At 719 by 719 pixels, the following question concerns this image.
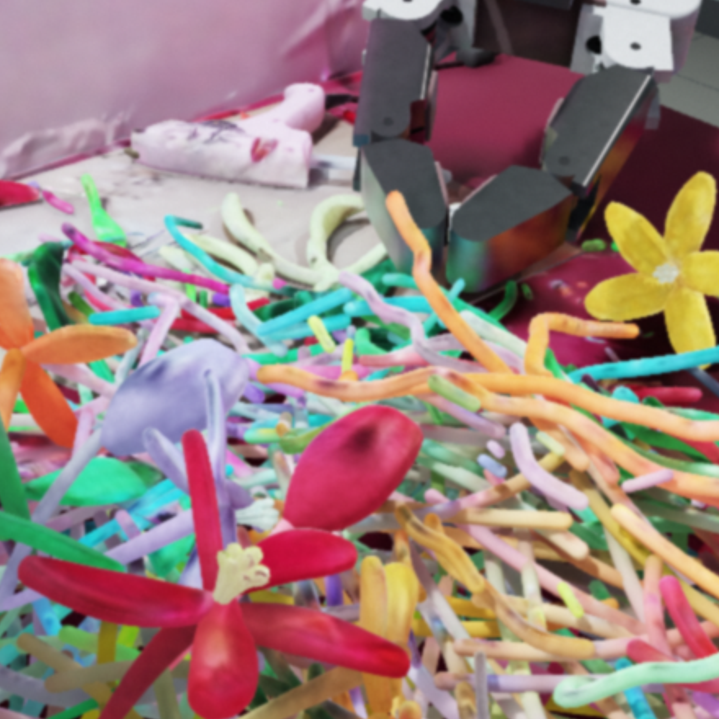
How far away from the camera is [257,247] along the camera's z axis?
2.233ft

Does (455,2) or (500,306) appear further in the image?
(500,306)

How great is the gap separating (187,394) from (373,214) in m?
0.170

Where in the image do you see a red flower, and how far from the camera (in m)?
[221, 692], 0.272 m

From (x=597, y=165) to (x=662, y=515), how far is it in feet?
0.558

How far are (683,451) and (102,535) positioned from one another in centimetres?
21.5

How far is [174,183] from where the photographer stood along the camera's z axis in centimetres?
75.9

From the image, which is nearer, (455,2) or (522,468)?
(522,468)

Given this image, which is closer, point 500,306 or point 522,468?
point 522,468

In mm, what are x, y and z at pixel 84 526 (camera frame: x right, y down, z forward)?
(-111, 68, 498)

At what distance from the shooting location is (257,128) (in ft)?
2.524

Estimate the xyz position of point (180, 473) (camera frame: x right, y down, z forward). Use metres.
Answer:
(-0.051, 0.033, 0.354)

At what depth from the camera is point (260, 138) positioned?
75.7cm

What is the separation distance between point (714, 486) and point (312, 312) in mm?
207

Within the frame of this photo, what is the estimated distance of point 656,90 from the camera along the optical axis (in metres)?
0.577

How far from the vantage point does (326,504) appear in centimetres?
37.0

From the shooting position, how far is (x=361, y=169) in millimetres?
541

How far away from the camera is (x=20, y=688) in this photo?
383mm
